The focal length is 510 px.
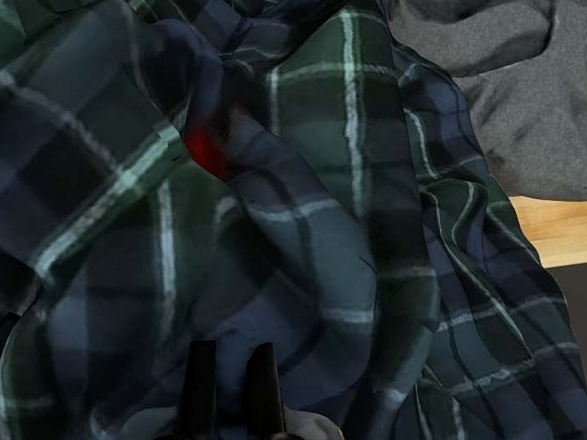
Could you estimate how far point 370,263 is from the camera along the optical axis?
0.148 meters

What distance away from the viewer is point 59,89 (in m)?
0.121

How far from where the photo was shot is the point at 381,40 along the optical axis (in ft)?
0.678

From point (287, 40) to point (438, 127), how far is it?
0.148 m

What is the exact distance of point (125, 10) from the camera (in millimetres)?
123

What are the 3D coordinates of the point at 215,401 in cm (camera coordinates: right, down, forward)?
(-1.8, 4.1, 11.6)

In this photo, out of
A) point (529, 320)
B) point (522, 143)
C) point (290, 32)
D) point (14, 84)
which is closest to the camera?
point (14, 84)

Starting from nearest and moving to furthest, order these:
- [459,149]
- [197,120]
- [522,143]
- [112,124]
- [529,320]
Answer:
[112,124]
[197,120]
[529,320]
[459,149]
[522,143]

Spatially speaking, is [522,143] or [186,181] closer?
[186,181]

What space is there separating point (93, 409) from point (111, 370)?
1.1 centimetres

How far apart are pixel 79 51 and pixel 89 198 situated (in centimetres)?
3.9

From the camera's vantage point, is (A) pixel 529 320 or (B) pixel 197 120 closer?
(B) pixel 197 120

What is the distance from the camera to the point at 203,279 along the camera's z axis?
0.427 feet

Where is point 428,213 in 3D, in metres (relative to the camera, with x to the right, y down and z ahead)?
(0.067, -0.003, 0.263)

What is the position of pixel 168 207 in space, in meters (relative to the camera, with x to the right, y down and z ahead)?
(-0.037, -0.004, 0.147)

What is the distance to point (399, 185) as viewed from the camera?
18.0cm

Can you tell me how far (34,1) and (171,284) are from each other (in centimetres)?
8.1

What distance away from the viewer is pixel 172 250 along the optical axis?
0.144m

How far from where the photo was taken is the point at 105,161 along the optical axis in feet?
0.444

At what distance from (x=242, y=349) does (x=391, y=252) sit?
7.2 centimetres

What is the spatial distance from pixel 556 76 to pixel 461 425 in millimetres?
392

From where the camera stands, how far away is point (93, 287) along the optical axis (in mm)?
138
